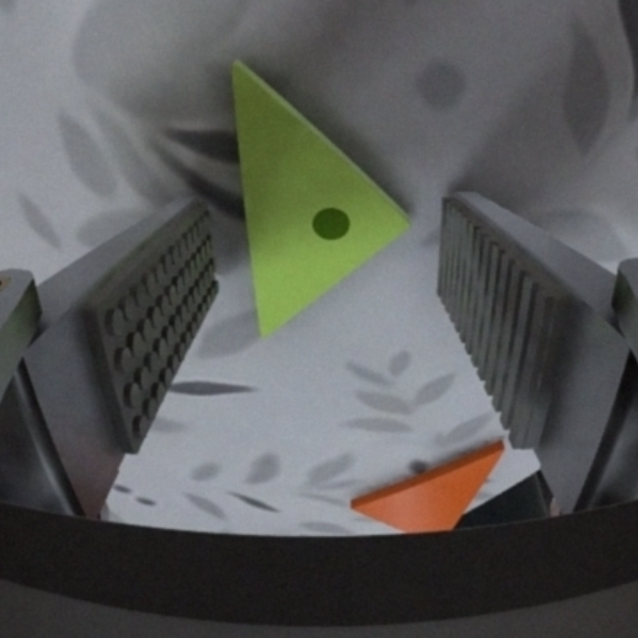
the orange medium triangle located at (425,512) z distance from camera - 7.5 in
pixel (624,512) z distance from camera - 0.8 in
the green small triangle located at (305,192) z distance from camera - 3.6 in
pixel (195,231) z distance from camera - 3.4 in
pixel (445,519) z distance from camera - 7.8 in
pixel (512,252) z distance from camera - 2.4 in
